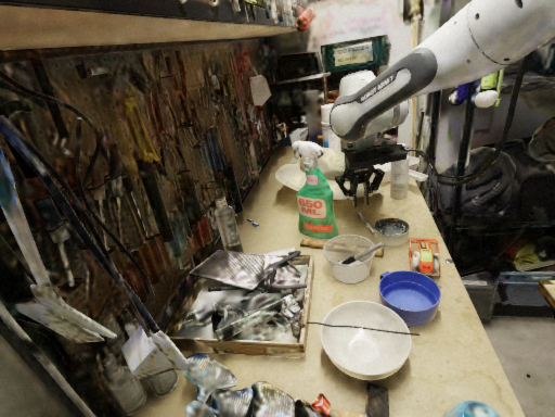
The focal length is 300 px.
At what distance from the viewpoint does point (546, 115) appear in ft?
5.028

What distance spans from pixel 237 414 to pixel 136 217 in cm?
37.9

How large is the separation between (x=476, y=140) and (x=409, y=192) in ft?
3.231

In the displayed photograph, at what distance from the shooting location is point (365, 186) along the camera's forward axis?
846mm

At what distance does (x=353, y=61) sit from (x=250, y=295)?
1210 millimetres

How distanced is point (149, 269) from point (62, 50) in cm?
38.1

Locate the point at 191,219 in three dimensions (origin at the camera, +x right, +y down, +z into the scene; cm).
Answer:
(-21.2, 2.8, 74.4)

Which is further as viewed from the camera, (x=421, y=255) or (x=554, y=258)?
(x=554, y=258)

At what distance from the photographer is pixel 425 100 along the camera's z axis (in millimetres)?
1603

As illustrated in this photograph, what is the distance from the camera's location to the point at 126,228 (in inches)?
21.79

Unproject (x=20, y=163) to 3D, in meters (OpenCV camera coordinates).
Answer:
(-0.305, -0.053, 0.359)

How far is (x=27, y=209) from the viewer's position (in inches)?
15.25

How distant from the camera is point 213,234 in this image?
35.11 inches

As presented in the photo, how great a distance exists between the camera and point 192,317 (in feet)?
2.077

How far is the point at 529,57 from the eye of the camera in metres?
0.491

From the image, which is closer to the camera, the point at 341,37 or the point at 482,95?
the point at 482,95

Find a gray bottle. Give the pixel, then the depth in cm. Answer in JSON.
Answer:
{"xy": [224, 223], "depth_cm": 75.8}

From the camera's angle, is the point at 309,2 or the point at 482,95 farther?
the point at 309,2
